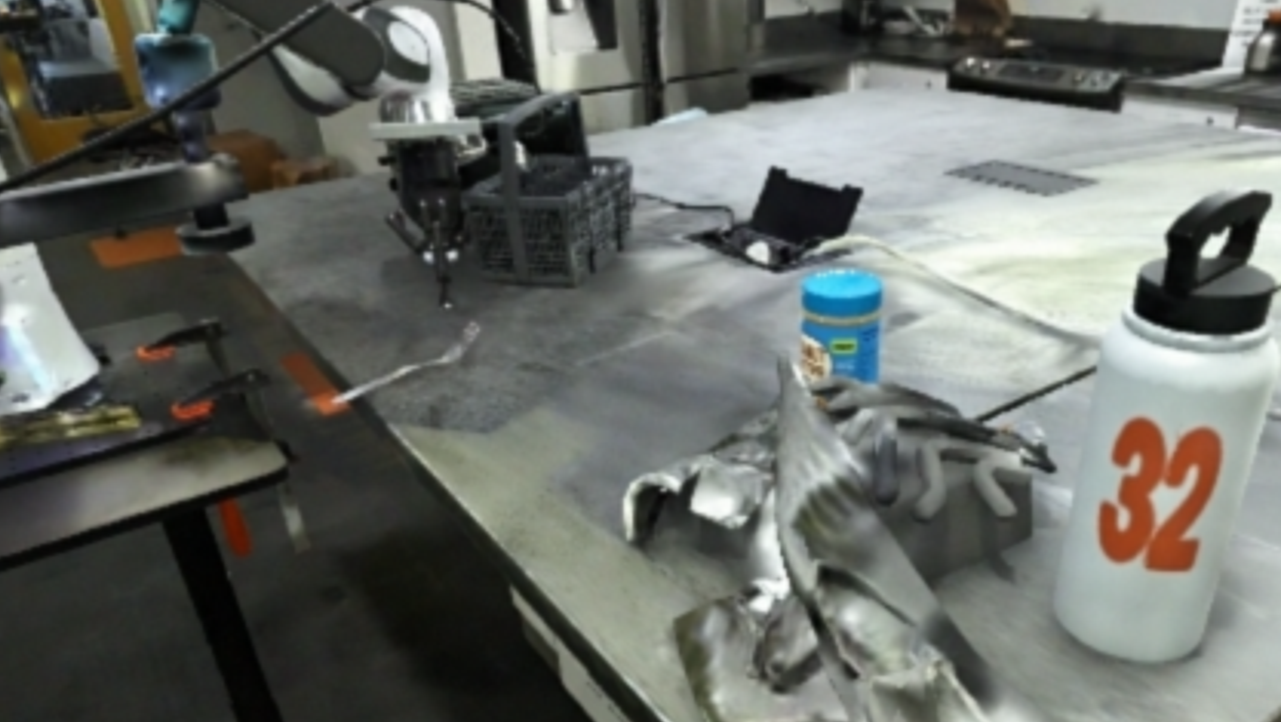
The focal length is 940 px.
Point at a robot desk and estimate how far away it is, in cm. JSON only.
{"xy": [56, 474], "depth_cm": 98.0}
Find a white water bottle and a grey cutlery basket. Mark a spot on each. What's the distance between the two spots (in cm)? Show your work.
White water bottle: at (1156, 382), depth ≈ 49.9 cm
Grey cutlery basket: at (548, 238), depth ≈ 120.1 cm
Offset in the image plane ≈ 50.6 cm
Depth offset = 120.1 − 49.9 = 70.2 cm
Total distance = √(offset in the image plane² + depth offset²) = √(50.6² + 70.2²) = 86.5 cm
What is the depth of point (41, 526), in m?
0.894
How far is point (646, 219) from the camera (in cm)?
150.2
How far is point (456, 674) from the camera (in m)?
2.007
